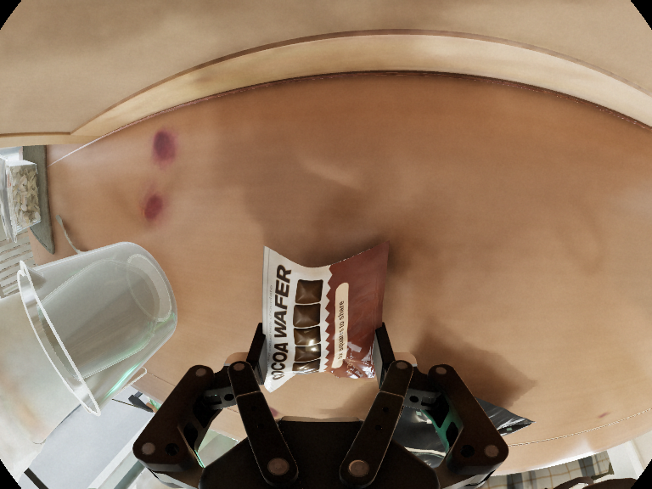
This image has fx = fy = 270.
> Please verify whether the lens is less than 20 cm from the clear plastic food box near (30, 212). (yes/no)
No.
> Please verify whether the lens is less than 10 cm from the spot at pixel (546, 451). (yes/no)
No.
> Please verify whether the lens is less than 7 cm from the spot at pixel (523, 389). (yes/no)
No.
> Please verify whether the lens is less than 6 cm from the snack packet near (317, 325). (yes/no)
No.
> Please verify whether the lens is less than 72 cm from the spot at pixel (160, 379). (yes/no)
Yes.
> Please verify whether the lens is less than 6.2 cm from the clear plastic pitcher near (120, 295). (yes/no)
No.
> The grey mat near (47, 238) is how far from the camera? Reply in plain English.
The grey mat near (47, 238) lies at roughly 29.1 cm from the camera.
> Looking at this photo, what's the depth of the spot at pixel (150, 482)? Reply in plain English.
Judging by eye, the spot at pixel (150, 482) is 26.4 cm from the camera.
